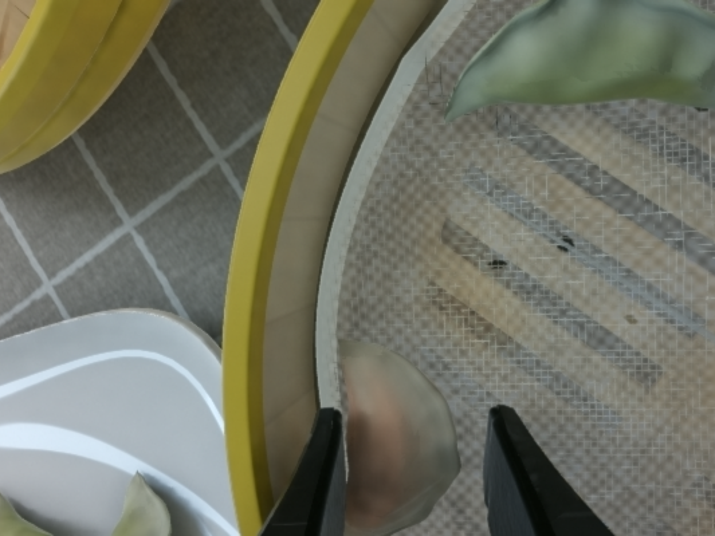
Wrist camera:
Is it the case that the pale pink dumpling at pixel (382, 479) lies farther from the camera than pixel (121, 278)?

no

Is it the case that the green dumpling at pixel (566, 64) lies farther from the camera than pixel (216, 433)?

no

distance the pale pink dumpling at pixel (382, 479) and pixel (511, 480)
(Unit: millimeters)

29

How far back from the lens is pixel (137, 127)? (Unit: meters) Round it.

0.19

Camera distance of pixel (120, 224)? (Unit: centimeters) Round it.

20

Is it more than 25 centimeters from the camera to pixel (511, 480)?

no

